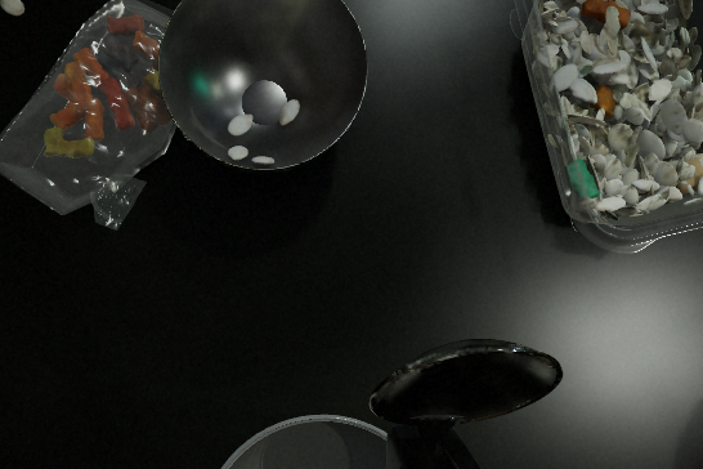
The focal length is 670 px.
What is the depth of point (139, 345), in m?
0.44
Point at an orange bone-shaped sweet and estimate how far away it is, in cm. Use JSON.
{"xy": [590, 7], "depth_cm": 41.9}
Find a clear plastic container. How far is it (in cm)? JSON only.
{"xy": [551, 110], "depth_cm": 38.7}
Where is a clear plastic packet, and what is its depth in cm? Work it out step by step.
Pixel: (101, 106)
Opposite edges: (44, 203), (170, 9)
Size in the image = √((170 − 44)² + (203 − 9)²) = 231 px
True size ≈ 15.4 cm
Depth = focal length × true size / size in the image = 670 × 15.4 / 231 = 44.7 cm
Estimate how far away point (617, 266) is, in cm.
44.7
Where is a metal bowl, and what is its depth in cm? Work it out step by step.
Pixel: (202, 45)
Opposite edges: (159, 86), (365, 86)
Size in the image = 365 − 159 = 206 px
True size ≈ 12.3 cm
Depth = focal length × true size / size in the image = 670 × 12.3 / 206 = 40.0 cm
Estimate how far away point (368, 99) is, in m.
0.45
